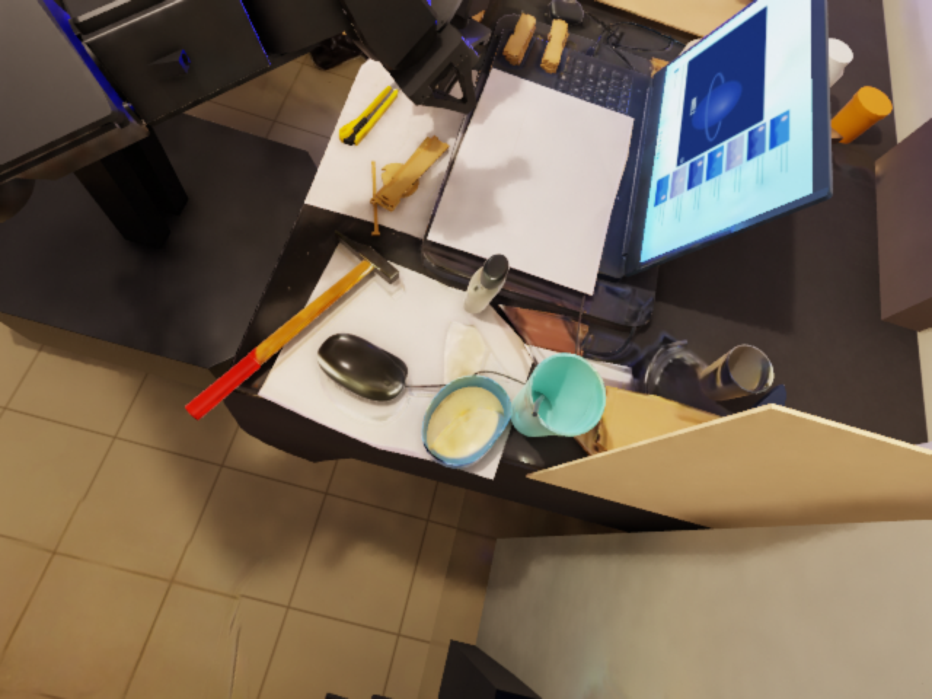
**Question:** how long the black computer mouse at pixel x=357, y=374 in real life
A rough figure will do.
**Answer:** 10 cm

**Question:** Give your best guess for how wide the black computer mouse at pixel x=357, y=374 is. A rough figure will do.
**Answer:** 6 cm

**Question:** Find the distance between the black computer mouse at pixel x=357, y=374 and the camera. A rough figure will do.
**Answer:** 57 cm

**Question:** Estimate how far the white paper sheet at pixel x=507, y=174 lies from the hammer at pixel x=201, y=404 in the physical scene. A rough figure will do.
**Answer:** 46 cm

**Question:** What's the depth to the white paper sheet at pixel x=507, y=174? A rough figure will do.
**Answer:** 70 cm

